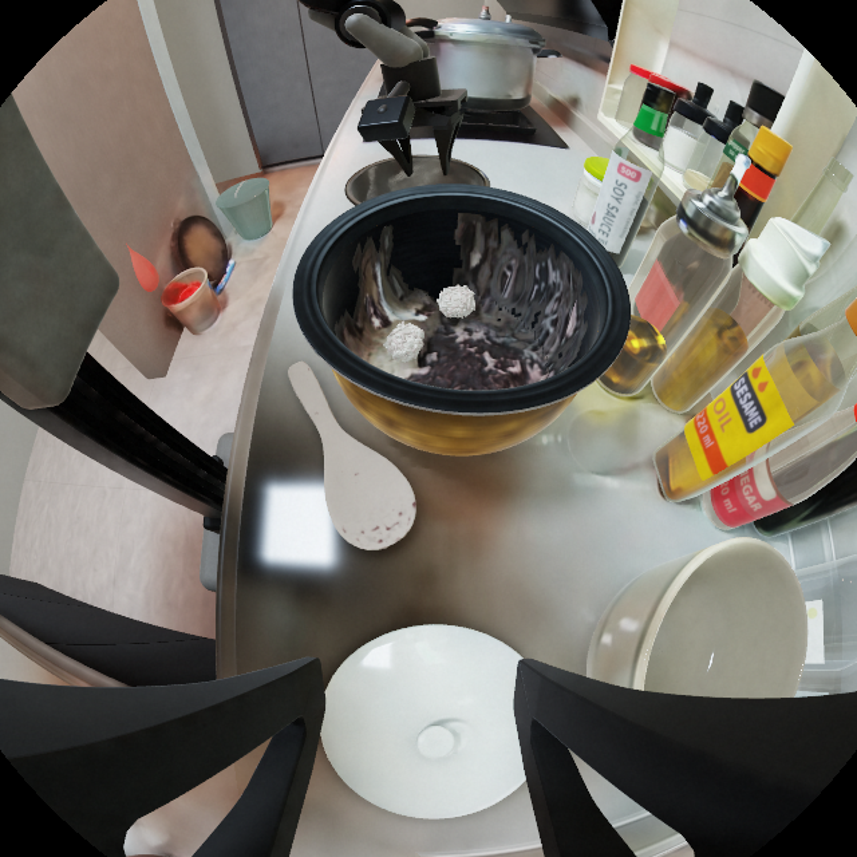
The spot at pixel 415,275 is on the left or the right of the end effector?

Left

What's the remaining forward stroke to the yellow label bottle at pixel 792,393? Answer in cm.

7.2 cm

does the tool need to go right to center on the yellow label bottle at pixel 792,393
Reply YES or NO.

YES

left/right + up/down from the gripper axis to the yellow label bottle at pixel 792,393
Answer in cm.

21.7 cm to the right, then 8.0 cm up

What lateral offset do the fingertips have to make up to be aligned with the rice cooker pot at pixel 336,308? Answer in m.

0.077 m to the left

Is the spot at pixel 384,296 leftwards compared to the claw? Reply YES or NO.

YES

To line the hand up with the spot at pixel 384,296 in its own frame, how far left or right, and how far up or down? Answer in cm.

4.1 cm to the left, then 20.2 cm up

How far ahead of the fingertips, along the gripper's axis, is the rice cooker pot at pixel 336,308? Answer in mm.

224 mm

